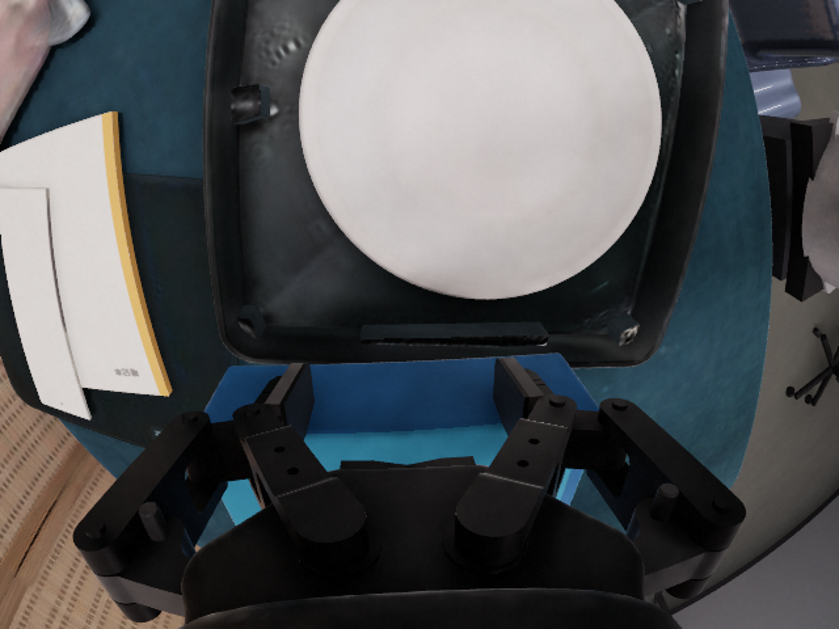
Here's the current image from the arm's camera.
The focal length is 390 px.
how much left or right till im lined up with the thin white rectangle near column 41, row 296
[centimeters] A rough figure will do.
29 centimeters left
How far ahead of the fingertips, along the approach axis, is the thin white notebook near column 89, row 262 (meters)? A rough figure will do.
0.08 meters
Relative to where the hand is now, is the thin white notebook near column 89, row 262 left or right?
left
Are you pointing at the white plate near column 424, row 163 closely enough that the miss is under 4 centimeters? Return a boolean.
false
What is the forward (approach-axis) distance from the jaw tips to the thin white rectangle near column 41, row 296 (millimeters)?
79 millimeters
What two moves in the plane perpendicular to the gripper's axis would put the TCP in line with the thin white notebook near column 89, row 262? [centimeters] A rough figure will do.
22 centimeters left / 5 centimeters up
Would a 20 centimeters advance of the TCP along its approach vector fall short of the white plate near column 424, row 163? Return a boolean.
false
